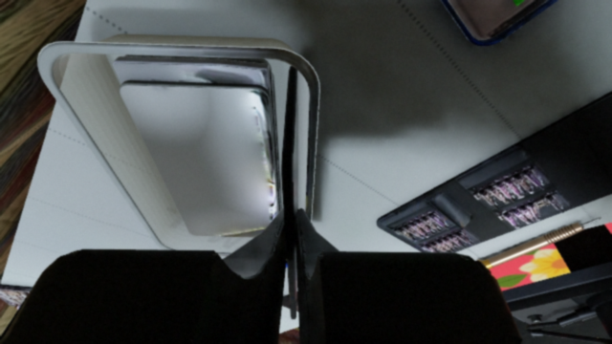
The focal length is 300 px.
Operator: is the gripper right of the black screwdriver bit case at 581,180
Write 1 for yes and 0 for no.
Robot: 0
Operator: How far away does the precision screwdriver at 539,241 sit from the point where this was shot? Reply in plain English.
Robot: Its depth is about 27.6 centimeters.
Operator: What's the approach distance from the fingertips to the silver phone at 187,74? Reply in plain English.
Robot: Something like 4.3 centimeters.
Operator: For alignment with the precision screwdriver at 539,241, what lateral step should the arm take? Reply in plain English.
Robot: Maybe 21.9 centimeters to the right.
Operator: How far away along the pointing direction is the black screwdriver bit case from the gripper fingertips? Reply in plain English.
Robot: 5.8 centimeters more.
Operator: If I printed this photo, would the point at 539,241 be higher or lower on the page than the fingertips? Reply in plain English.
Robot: The point at 539,241 is lower in the photo.
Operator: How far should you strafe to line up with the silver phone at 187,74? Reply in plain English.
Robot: 4.8 centimeters to the left, approximately.
